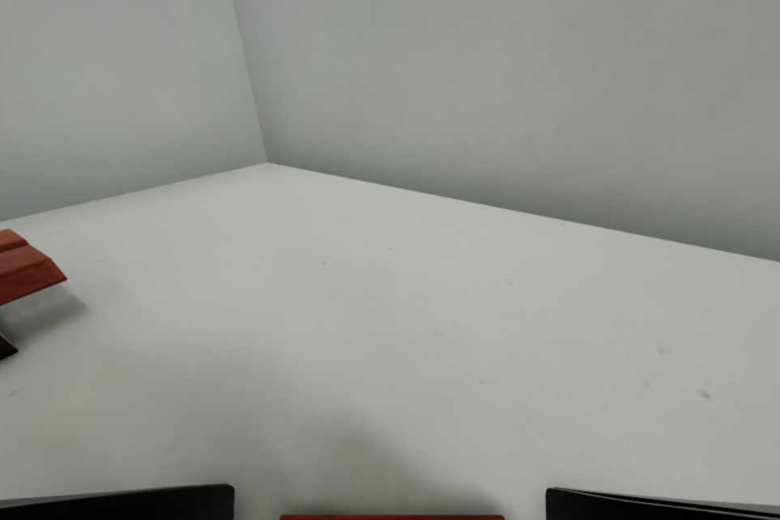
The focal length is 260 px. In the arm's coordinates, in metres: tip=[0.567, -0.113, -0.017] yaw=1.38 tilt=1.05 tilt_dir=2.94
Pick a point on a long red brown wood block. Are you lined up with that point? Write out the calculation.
Long red brown wood block: at (19, 277)
Going straight down, the gripper lands at: (389, 512)
Error right in the picture ≈ -0.181 m
Error up in the picture ≈ 0.075 m
Picture right, in the arm's axes = (cos(yaw), sin(yaw)) = (cos(1.38), sin(1.38)) = (0.190, 0.982)
Picture up, in the arm's axes = (-sin(yaw), cos(yaw)) = (-0.982, 0.190)
Move = error right × picture right + error up × picture up = -0.181 × (0.190, 0.982) + 0.075 × (-0.982, 0.190) = (-0.108, -0.163) m
Target = tip + move = (0.567, -0.113) + (-0.108, -0.163) = (0.459, -0.276) m
Distance to move = √((-0.108)² + (-0.163)²) = 0.196 m
Lined up (within 0.02 m)? 0.196 ≥ 0.02, so no
